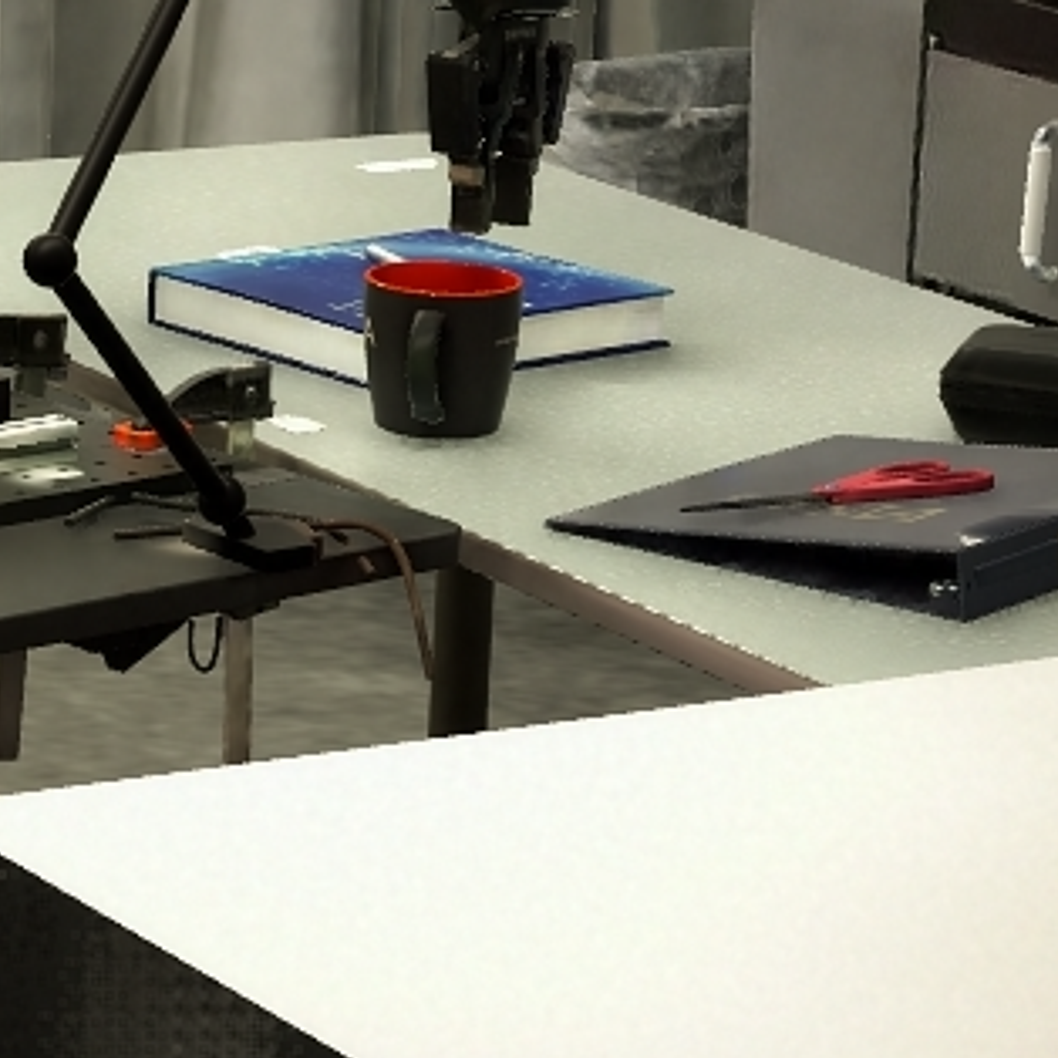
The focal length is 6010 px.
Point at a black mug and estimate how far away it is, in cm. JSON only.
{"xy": [443, 352], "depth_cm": 332.1}
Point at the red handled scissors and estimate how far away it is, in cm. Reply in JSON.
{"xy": [877, 483], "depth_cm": 316.1}
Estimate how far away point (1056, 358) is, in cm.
336.3
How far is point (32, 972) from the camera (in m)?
2.013
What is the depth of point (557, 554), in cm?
311.3
